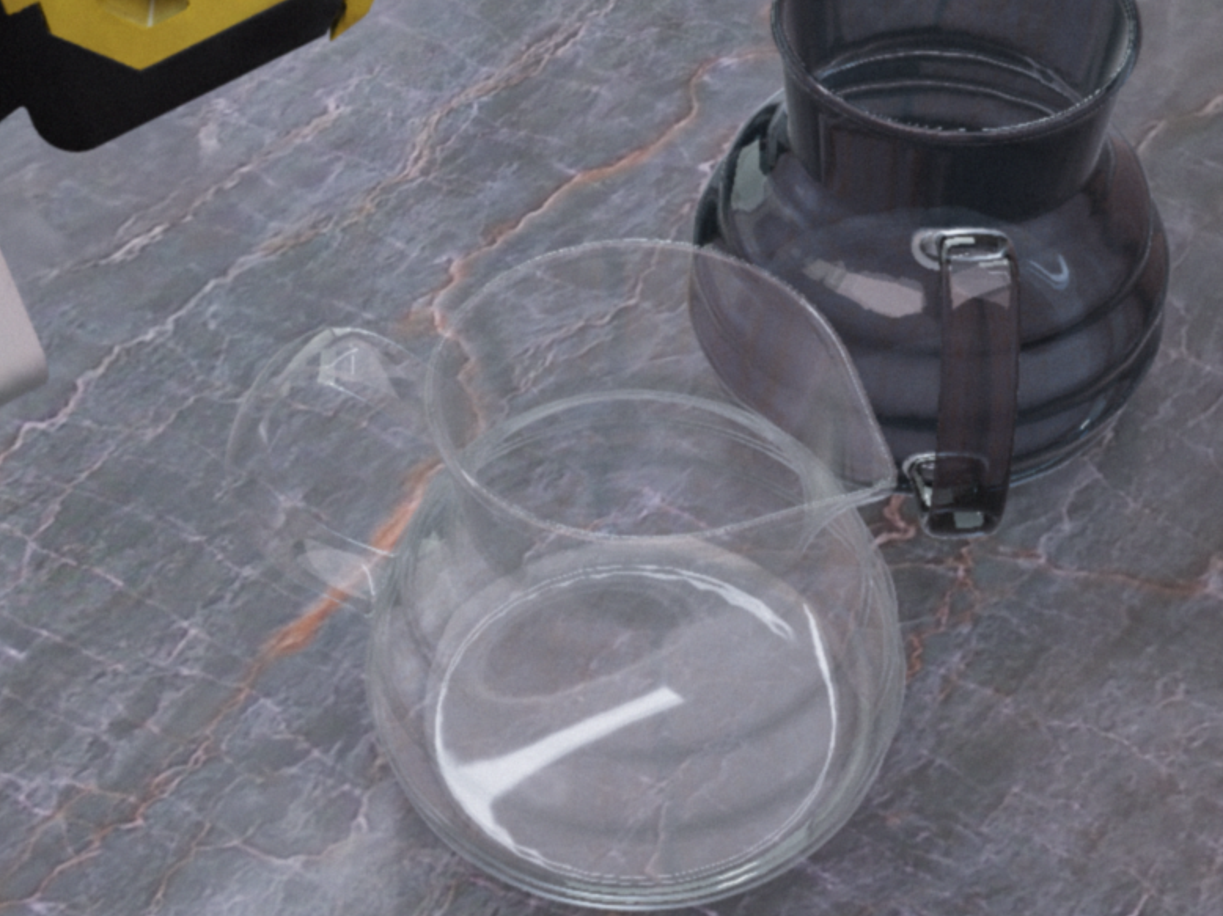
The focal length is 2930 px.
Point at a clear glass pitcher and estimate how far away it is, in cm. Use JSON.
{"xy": [605, 633], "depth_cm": 52.2}
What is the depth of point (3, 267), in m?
0.275
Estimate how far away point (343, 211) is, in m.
0.694
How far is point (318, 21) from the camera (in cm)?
33.9
